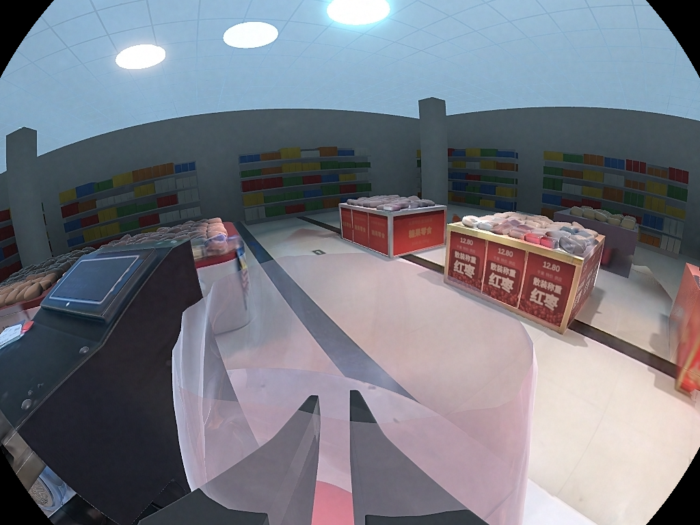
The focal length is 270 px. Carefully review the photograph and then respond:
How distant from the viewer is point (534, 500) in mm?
250

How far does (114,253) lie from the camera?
0.652 ft

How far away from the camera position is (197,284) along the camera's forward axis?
24.8 cm

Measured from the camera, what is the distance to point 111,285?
15.8 cm

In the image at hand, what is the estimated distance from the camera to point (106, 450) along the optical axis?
0.317ft

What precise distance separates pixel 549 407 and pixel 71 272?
1.982 meters

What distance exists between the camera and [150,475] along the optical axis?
0.127 meters

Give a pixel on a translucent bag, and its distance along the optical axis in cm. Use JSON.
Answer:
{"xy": [445, 397], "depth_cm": 6.2}

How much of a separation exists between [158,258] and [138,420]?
0.137m

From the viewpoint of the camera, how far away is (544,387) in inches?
52.16

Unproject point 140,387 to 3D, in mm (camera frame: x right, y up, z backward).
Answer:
(-160, -96, -149)

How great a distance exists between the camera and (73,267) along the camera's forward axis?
0.186m

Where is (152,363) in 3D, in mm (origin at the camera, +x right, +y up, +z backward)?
(-159, -81, -168)

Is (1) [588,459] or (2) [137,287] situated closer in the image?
(2) [137,287]

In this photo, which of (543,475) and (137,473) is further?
(543,475)

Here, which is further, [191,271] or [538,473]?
[538,473]

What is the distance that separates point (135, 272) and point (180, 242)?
60 mm

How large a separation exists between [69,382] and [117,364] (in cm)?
4.5
